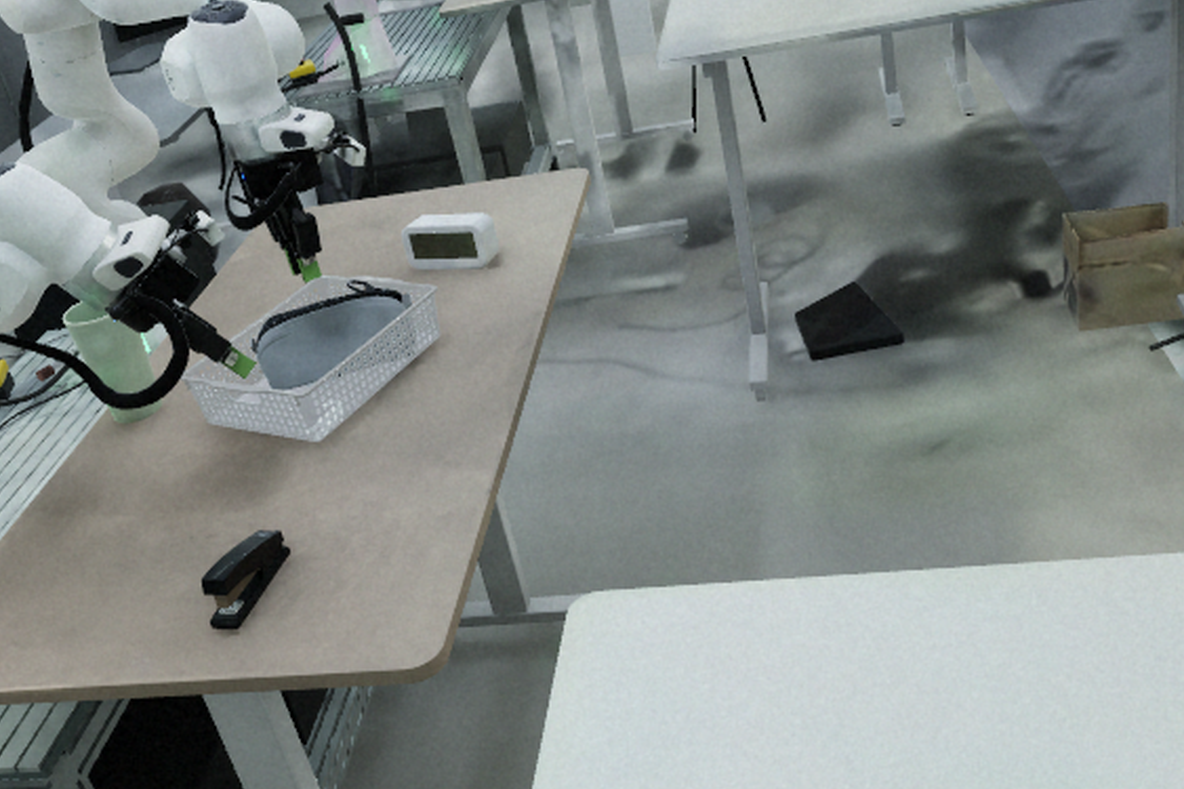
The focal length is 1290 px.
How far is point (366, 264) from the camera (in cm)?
202.2
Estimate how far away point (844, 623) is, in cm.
108.9
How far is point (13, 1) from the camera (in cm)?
178.0
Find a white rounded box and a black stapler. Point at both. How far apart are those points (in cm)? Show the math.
White rounded box: at (434, 238), depth ≈ 191.6 cm
Black stapler: at (236, 569), depth ≈ 127.3 cm
Gap across the image ≈ 40.1 cm
Depth gap = 191.6 − 127.3 = 64.3 cm
Total distance = √(gap across the image² + depth gap²) = √(40.1² + 64.3²) = 75.8 cm
